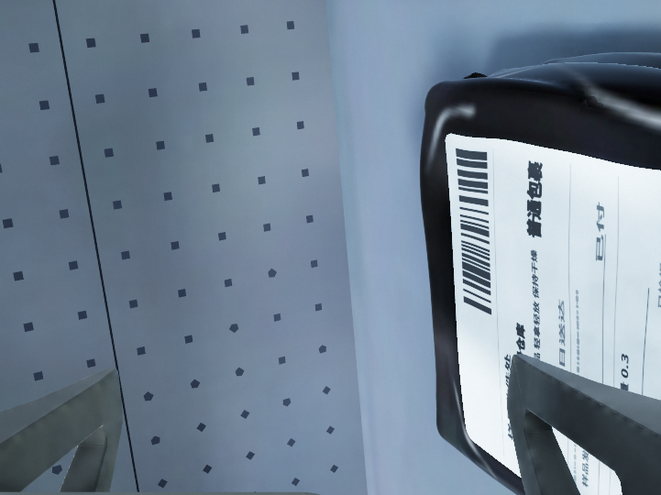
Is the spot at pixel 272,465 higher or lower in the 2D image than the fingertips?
In the 2D image, the spot at pixel 272,465 appears lower than the fingertips.
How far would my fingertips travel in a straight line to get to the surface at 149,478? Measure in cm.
My estimate: 26.7 cm.
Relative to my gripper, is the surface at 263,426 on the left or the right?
My answer: left.
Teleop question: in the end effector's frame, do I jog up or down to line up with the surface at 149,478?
In gripper coordinates, the vertical direction toward the surface at 149,478 is down.
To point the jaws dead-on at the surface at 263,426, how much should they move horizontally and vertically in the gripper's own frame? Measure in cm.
The gripper should go 2.6 cm left and 16.5 cm down.
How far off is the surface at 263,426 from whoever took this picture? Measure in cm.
Looks like 45.0 cm.
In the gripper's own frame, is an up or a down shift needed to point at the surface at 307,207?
For pointing at the surface at 307,207, the required vertical shift in the gripper frame is down.
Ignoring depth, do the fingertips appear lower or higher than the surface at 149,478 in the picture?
The fingertips are higher in the picture.
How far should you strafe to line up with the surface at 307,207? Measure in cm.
About 0.2 cm left, I think.
